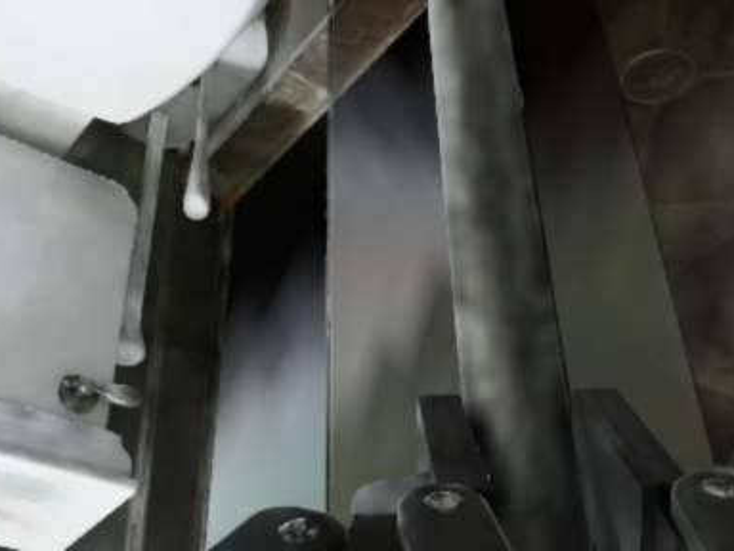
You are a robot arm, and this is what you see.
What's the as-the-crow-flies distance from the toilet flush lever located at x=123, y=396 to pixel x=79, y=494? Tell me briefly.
I'd say 4.2in.

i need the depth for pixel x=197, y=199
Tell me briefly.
Looks like 47.2in.

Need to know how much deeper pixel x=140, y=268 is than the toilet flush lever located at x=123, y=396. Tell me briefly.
Close to 10.0in.

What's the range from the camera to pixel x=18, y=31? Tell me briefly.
Approximately 38.5in.

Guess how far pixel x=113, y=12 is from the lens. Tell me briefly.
Close to 37.9in.

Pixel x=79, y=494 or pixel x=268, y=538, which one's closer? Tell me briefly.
Pixel x=268, y=538 sits closer.

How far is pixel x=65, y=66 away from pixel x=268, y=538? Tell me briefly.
roughly 38.6in

